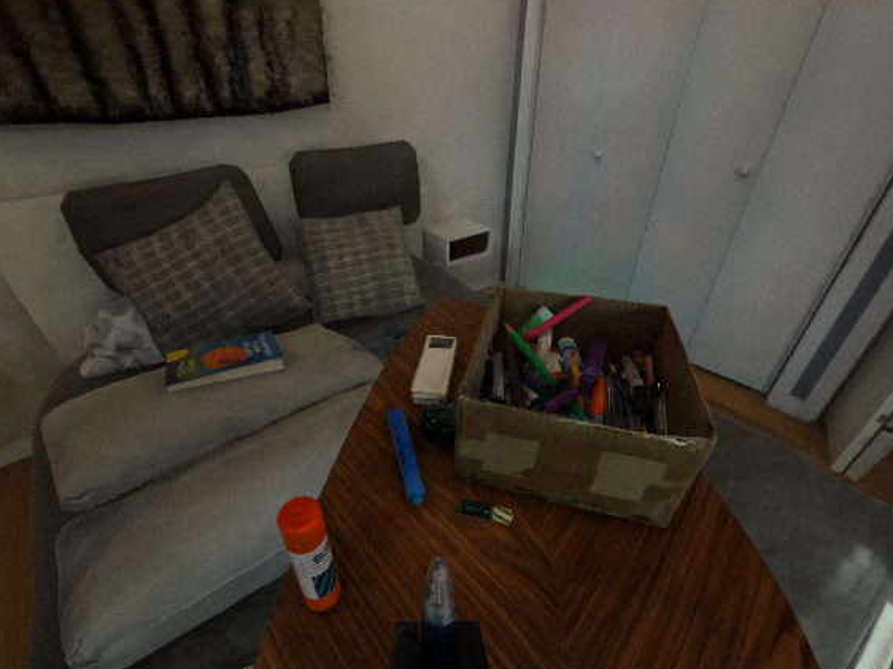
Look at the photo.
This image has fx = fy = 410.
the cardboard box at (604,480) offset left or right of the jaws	15 cm right
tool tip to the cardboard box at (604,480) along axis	22 cm
